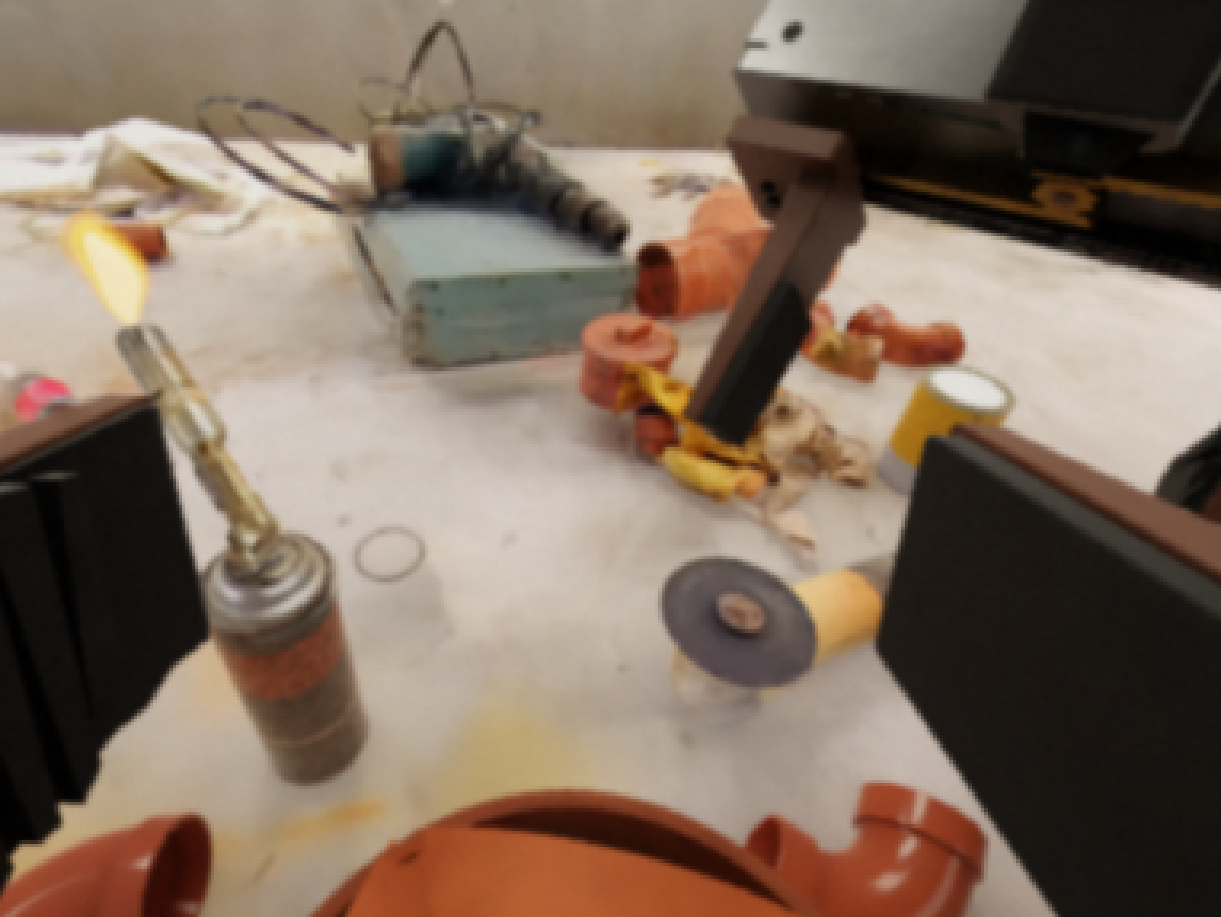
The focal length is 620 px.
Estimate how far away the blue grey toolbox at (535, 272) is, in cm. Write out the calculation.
Actual size ~ 33.8 cm
Endpoints: (377, 292), (635, 260)
Size in pixels = sqrt((635 - 377)**2 + (292 - 260)**2) = 260 px
Distance from the camera = focal length * actual size / size in pixels = 620 * 33.8 / 260 = 80.6 cm
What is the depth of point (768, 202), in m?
0.16
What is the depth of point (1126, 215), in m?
0.12
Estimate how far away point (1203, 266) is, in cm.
11.6
